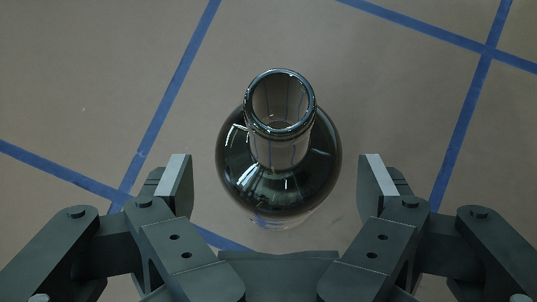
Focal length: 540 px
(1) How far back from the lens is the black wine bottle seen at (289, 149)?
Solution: 23.0 centimeters
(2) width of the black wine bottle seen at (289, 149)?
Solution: 6.9 centimeters
